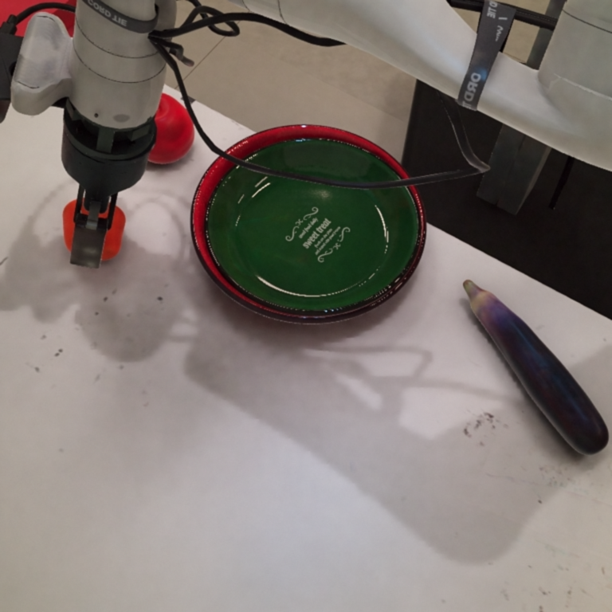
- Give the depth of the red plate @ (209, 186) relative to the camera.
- 86.4 centimetres
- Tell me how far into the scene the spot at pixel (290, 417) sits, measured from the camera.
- 77.8 centimetres
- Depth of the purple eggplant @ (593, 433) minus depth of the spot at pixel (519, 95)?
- 31.6 centimetres
